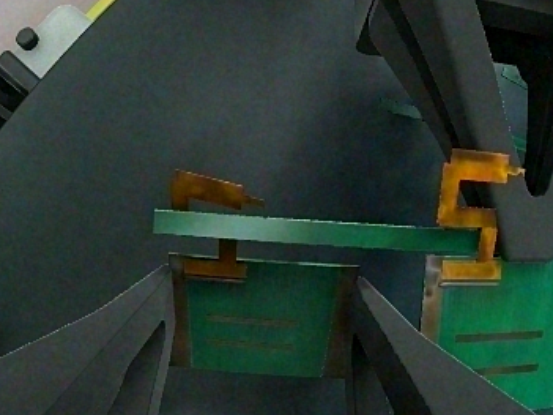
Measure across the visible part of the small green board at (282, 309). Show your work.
Real size ~ 4.5 cm
Edge pixels: (173, 300), (347, 315)
Size in pixels = sqrt((347 - 173)**2 + (315 - 300)**2) = 175 px
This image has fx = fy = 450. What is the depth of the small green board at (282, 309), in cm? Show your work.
Distance = focal length * real size / size in pixels = 450 * 4.5 / 175 = 11.6 cm
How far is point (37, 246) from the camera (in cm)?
17.0
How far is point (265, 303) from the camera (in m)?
0.111
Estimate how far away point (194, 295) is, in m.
0.111
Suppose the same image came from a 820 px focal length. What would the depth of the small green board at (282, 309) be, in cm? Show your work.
Distance = focal length * real size / size in pixels = 820 * 4.5 / 175 = 21.1 cm
